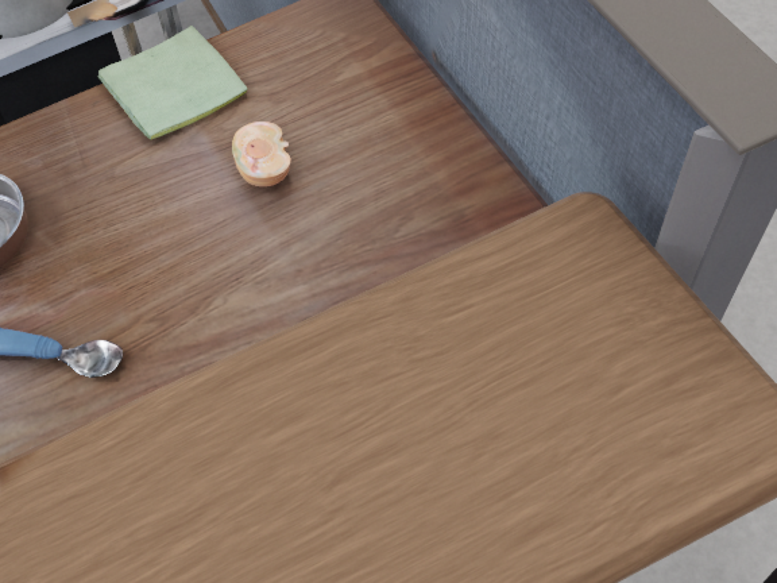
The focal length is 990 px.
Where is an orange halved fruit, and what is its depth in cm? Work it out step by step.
Pixel: (262, 150)
Opposite edges: (233, 153), (288, 153)
Span in the image = 288 - 233 = 55 px
True span ≈ 4.6 cm
Distance = focal length · true span / span in the image = 990 · 4.6 / 55 = 82.8 cm
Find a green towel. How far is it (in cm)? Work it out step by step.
Pixel: (192, 64)
Opposite edges: (122, 108), (223, 58)
Span in the image = √((223 - 122)² + (108 - 58)²) = 113 px
True span ≈ 10.7 cm
Distance = focal length · true span / span in the image = 990 · 10.7 / 113 = 93.7 cm
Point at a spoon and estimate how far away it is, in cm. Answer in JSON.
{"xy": [104, 362], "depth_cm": 77.7}
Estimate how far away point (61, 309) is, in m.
0.813
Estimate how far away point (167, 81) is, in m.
0.930
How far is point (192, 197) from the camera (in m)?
0.859
